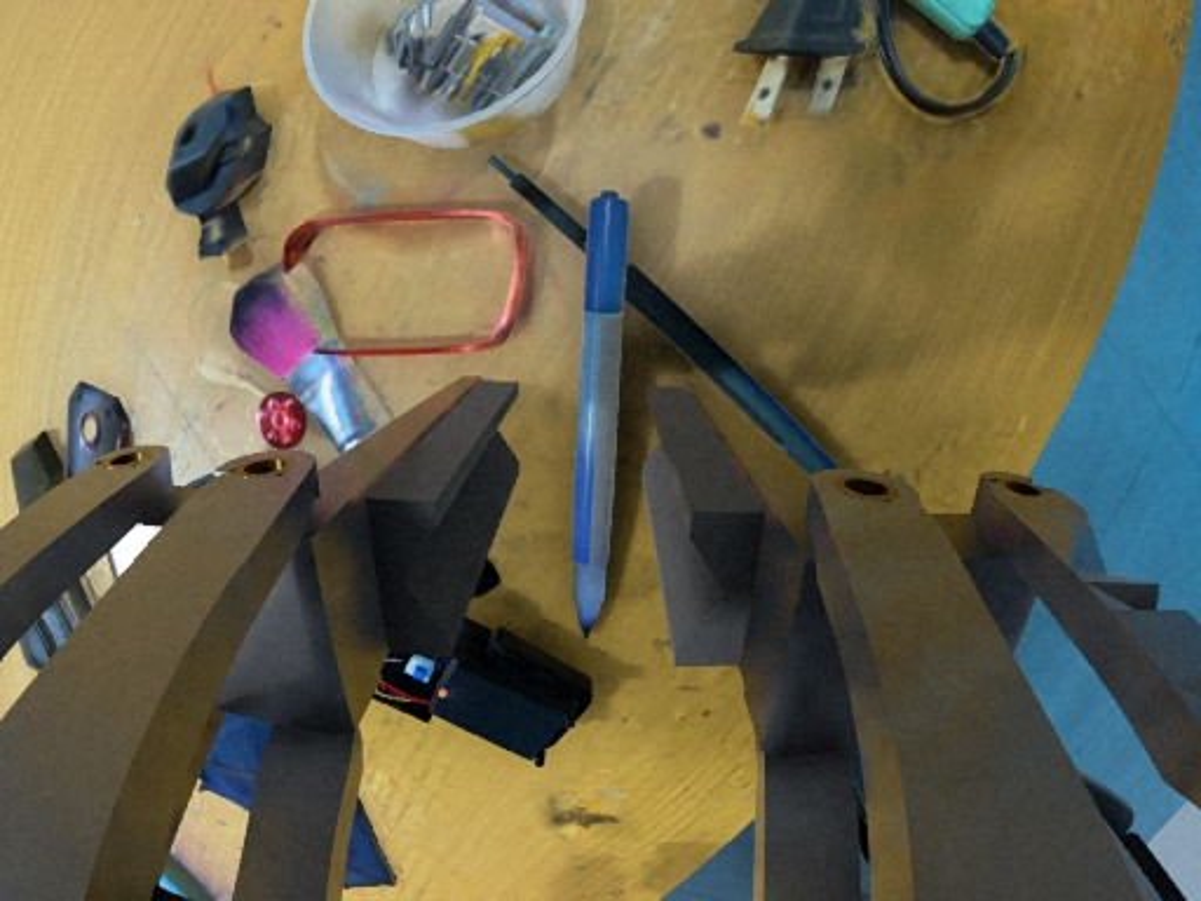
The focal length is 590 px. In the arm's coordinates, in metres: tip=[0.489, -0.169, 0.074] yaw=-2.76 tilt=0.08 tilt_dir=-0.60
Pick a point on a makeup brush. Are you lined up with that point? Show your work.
Makeup brush: at (299, 320)
Spot straight below the gripper: (589, 408)
Offset right in the image: about -0.081 m
Offset up in the image: about 0.022 m
Image right, in the arm's axes = (cos(yaw), sin(yaw)) = (cos(-2.76), sin(-2.76)) = (-0.928, -0.372)
Image up, in the arm's axes = (-sin(yaw), cos(yaw)) = (0.372, -0.928)
Move = offset right * image right + offset up * image up = -0.081 * (-0.928, -0.372) + 0.022 * (0.372, -0.928) = (0.083, 0.010) m
Target = tip + move = (0.489, -0.169) + (0.083, 0.010) = (0.572, -0.159) m
Length of the move = sqrt(0.083^2 + 0.010^2) = 0.084 m
Lined up (within 0.02 m)? 0.084 >= 0.02, so no
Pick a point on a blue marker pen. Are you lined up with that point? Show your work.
Blue marker pen: at (587, 599)
Spot straight below the gripper: (589, 408)
Offset right in the image: about 0.000 m
Offset up in the image: about -0.055 m
Image right, in the arm's axes = (cos(yaw), sin(yaw)) = (cos(-2.76), sin(-2.76)) = (-0.928, -0.372)
Image up, in the arm's axes = (-sin(yaw), cos(yaw)) = (0.372, -0.928)
Move = offset right * image right + offset up * image up = 0.000 * (-0.928, -0.372) + (-0.055) * (0.372, -0.928) = (-0.020, 0.051) m
Target = tip + move = (0.489, -0.169) + (-0.020, 0.051) = (0.469, -0.118) m
Length of the move = sqrt((-0.020)^2 + 0.051^2) = 0.055 m
Lined up (within 0.02 m)? 0.055 >= 0.02, so no
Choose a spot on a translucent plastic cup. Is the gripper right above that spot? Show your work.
Translucent plastic cup: at (353, 31)
Spot straight below the gripper: (589, 408)
Offset right in the image: about -0.066 m
Offset up in the image: about 0.102 m
Image right, in the arm's axes = (cos(yaw), sin(yaw)) = (cos(-2.76), sin(-2.76)) = (-0.928, -0.372)
Image up, in the arm's axes = (-sin(yaw), cos(yaw)) = (0.372, -0.928)
Move = offset right * image right + offset up * image up = -0.066 * (-0.928, -0.372) + 0.102 * (0.372, -0.928) = (0.099, -0.070) m
Target = tip + move = (0.489, -0.169) + (0.099, -0.070) = (0.588, -0.239) m
Length of the move = sqrt(0.099^2 + (-0.070)^2) = 0.121 m
Lined up (within 0.02 m)? 0.121 >= 0.02, so no
